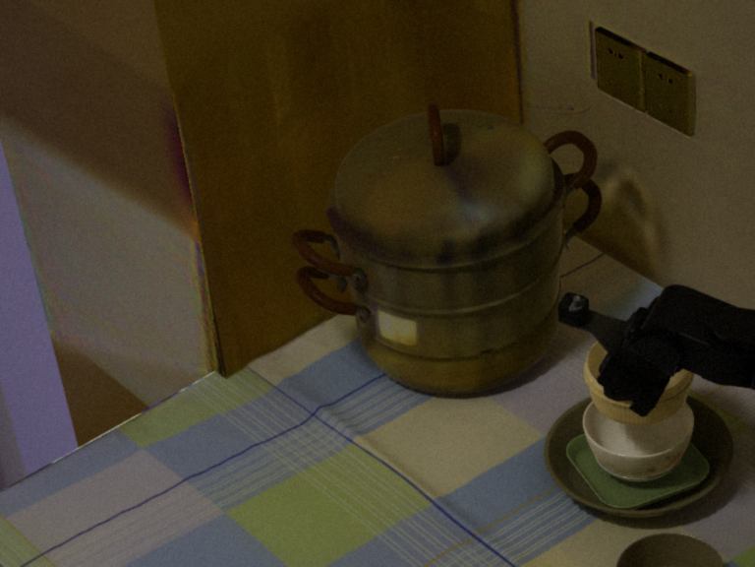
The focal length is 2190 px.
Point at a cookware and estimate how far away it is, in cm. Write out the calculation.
Position in the image: (458, 166)
Edge pixels: (338, 171), (561, 209)
Span in the image = √((561 − 338)² + (209 − 171)²) = 226 px
True span ≈ 26.1 cm
Distance = focal length × true span / span in the image = 2190 × 26.1 / 226 = 252.9 cm
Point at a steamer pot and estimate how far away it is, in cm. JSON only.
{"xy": [471, 358], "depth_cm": 254.3}
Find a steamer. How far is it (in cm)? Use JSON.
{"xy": [457, 283], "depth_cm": 246.1}
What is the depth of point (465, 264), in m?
2.44
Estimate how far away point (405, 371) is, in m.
2.58
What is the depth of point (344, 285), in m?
2.60
